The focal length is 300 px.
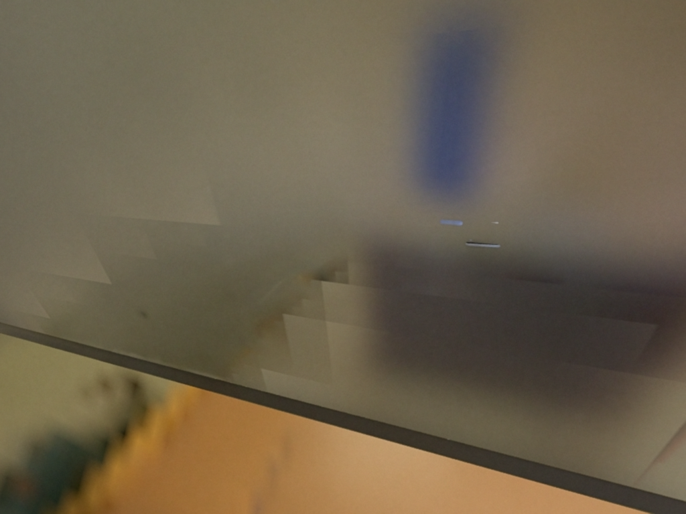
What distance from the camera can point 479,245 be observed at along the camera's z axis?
0.566 meters

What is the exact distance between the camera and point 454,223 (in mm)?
563

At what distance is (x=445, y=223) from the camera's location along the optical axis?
0.569m

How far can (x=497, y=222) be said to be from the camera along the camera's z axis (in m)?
0.540
